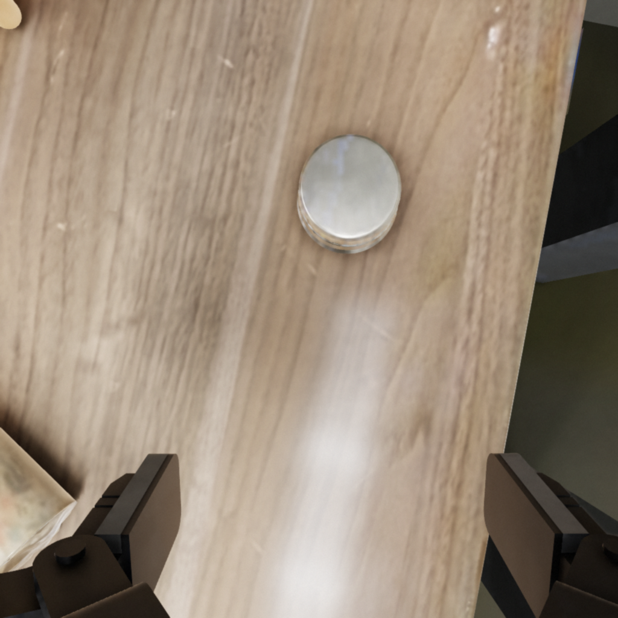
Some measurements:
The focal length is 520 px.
The metal lid at (353, 182) or the surface at (568, 364), farther from camera? the surface at (568, 364)
Is distance camera to the surface at (576, 591) smaller than 30 mm? Reply YES or NO. NO
Work out which of the surface at (551, 434) and the surface at (346, 191) is closer to the camera. the surface at (346, 191)
Estimate how far from the lens the surface at (237, 83) is. 207 mm
Checking: how far is the surface at (224, 60) from my camera right now? 207 mm
Camera distance of the surface at (64, 14)? 208 mm
How far is the surface at (64, 14) away from the metal lid at (353, 182)? 136 mm
